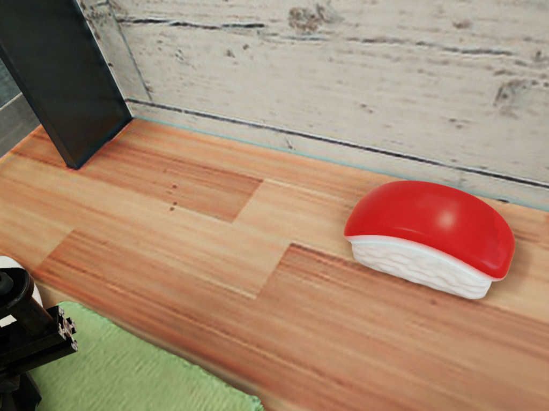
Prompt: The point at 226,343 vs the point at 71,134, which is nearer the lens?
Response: The point at 226,343

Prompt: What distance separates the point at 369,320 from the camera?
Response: About 18.4 centimeters

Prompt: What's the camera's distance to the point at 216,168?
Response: About 25.7 centimeters

